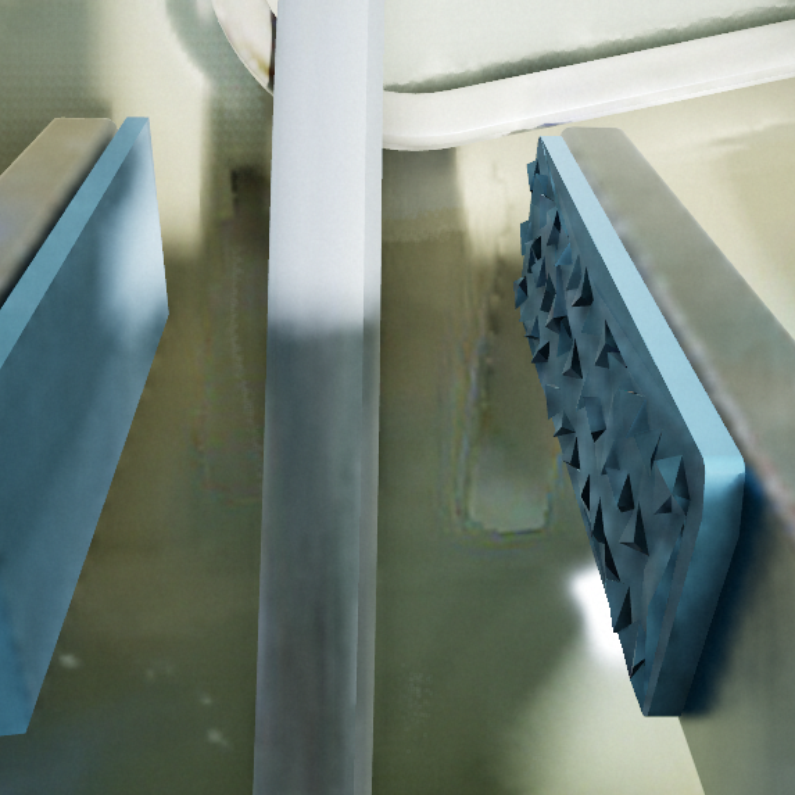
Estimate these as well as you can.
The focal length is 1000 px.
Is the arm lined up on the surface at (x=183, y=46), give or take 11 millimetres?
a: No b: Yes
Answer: a: No
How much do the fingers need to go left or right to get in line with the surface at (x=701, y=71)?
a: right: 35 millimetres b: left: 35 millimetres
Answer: a: right: 35 millimetres
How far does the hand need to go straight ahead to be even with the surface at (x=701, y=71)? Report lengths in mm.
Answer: 7 millimetres
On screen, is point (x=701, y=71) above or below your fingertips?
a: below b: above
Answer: b: above
